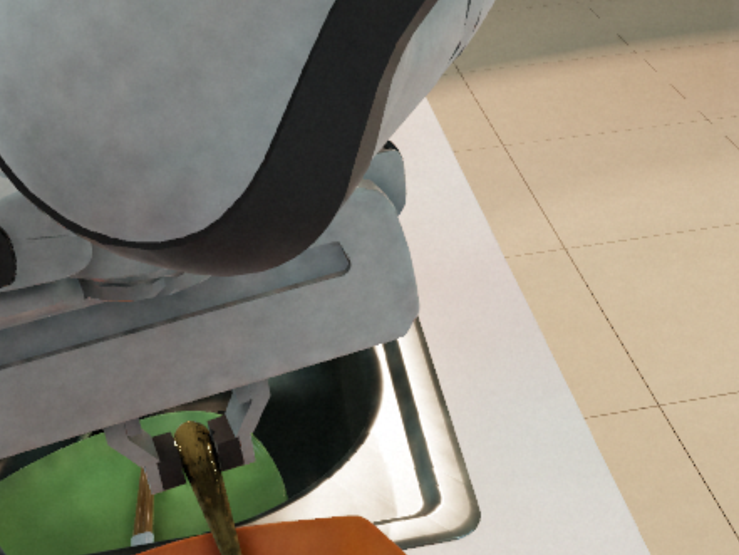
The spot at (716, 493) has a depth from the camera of 1.68m.
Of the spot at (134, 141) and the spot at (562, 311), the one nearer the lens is the spot at (134, 141).
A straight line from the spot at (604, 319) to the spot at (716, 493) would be 0.54m long.
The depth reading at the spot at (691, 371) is 1.96m.
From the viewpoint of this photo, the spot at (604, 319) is 2.13m away.
